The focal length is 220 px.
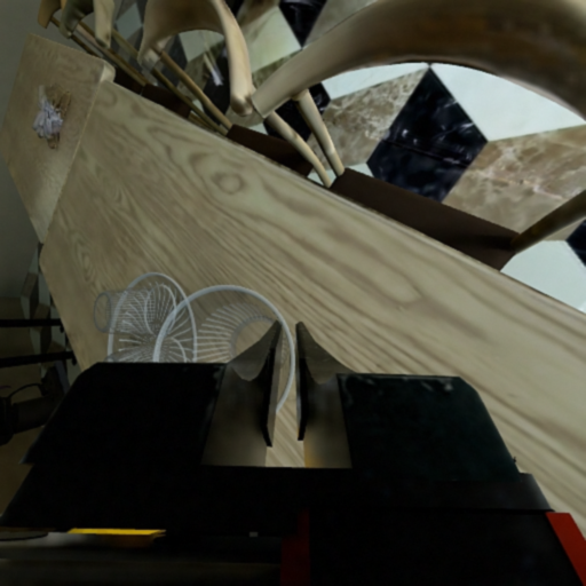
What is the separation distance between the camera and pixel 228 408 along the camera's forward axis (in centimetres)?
3.4

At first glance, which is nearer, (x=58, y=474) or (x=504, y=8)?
(x=58, y=474)

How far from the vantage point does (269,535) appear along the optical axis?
0.253 ft

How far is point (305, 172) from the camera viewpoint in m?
0.59

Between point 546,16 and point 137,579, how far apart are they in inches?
13.80

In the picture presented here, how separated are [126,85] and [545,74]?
5.649 feet

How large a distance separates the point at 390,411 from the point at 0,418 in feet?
2.36

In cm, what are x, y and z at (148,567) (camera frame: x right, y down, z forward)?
(-1.6, 3.0, 2.4)

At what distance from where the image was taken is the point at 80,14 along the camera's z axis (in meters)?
0.79

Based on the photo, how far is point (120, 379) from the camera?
30 millimetres

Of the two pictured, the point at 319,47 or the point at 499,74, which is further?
the point at 319,47

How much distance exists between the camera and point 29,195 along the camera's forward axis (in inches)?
33.06

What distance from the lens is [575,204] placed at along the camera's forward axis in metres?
0.22

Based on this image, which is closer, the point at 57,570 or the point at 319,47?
the point at 57,570

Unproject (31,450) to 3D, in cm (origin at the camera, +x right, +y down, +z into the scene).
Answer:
(-2.9, 1.8, 2.5)

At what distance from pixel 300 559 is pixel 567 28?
333mm

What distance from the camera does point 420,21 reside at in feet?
0.72
